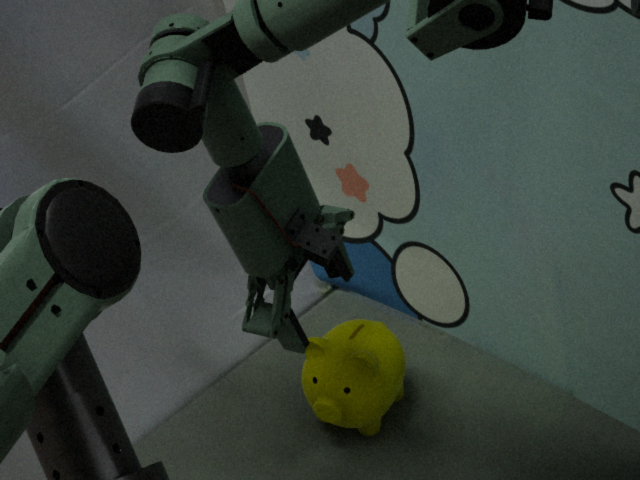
Of pixel (171, 72) and the yellow piggy bank at (356, 386), the one sitting further away is the yellow piggy bank at (356, 386).
Comparing pixel (517, 371) and pixel (89, 468), the smaller distance from the camera belongs to pixel (89, 468).
The camera sees pixel (510, 449) at a depth of 1.9 metres.
The range from the camera to pixel (559, 402) is 1.9 metres.
The distance separating the yellow piggy bank at (356, 386) and pixel (517, 371) is roughly 0.2 metres.
The image puts pixel (246, 135) at a depth of 1.7 metres.
The distance from the camera to pixel (283, 208) is 1.7 metres.
